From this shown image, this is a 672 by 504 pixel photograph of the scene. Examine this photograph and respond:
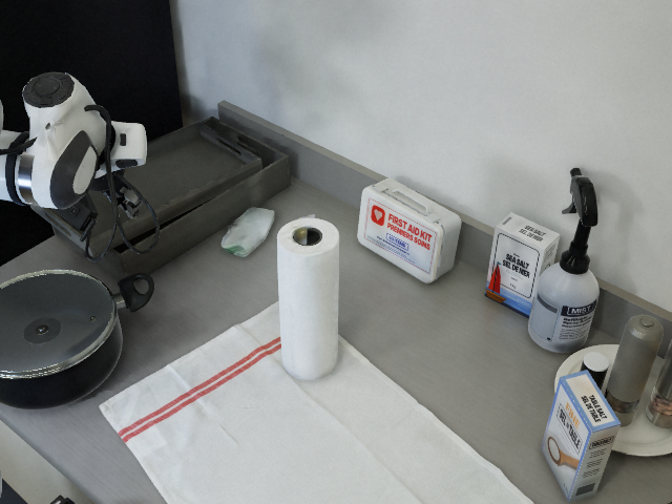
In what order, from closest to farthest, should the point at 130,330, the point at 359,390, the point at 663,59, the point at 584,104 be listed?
1. the point at 663,59
2. the point at 584,104
3. the point at 359,390
4. the point at 130,330

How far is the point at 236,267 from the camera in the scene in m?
1.626

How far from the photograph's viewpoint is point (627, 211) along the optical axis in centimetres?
135.2

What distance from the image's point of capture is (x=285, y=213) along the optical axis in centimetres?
175.4

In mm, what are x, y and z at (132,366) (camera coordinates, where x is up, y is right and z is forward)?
(-196, -346, 1432)

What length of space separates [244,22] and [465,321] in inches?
30.20

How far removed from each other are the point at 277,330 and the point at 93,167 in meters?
0.470

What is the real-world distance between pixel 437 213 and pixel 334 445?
0.483 metres

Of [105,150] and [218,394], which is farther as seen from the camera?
[218,394]

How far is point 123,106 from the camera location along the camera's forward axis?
1757 millimetres

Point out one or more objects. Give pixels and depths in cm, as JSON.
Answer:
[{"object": "clear glass lid", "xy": [57, 340], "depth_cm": 135.5}, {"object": "plastic bag", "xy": [254, 231], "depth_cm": 169.1}, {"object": "white paper towel roll", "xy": [306, 293], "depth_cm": 126.7}]

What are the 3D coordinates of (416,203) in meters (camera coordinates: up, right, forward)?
(0.091, 0.150, 1.572)

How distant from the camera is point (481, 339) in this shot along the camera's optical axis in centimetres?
147.7

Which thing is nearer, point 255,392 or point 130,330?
point 255,392

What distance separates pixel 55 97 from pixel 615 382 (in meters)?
0.908

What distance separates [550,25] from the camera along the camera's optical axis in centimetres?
127.3

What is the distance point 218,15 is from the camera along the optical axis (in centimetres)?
177.6

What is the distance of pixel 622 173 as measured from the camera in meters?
1.322
